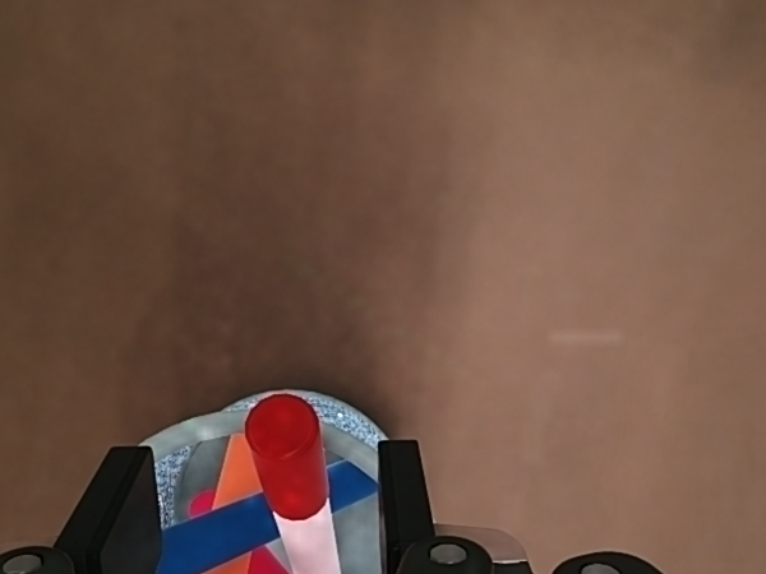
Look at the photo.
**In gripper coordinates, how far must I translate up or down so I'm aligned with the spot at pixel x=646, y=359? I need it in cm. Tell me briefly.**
It's 2.3 cm down in the gripper's frame.

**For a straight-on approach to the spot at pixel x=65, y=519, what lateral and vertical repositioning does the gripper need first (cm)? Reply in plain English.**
8.2 cm to the left and 7.6 cm down, then it's aligned.

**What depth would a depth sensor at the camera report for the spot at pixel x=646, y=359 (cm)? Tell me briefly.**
Roughly 30.8 cm.

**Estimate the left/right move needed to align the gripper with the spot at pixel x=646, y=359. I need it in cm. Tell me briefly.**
About 11.4 cm to the right.

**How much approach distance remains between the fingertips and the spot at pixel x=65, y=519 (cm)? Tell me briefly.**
13.1 cm more.

